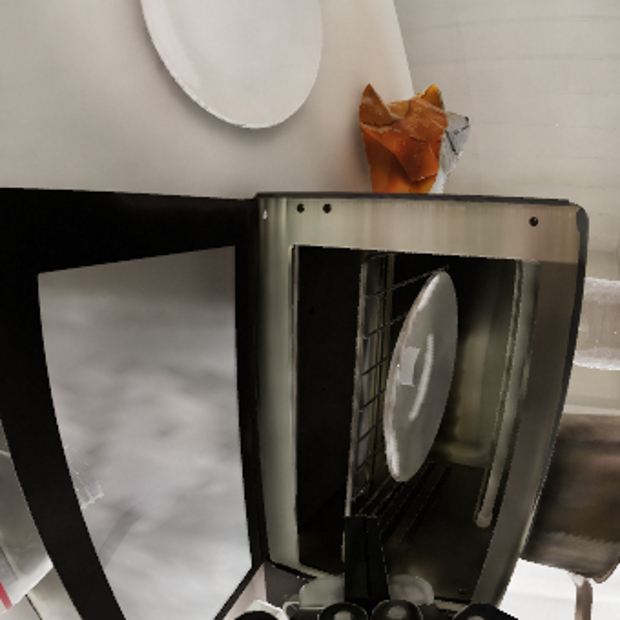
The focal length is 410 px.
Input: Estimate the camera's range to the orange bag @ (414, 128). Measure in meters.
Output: Around 0.379 m.
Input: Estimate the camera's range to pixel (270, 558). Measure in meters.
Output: Around 0.299 m.
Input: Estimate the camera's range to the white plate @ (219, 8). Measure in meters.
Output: Around 0.197 m.
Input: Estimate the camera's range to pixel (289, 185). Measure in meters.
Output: Around 0.295 m.
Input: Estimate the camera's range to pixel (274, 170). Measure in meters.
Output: Around 0.278 m.
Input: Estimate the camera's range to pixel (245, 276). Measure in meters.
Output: Around 0.236 m.
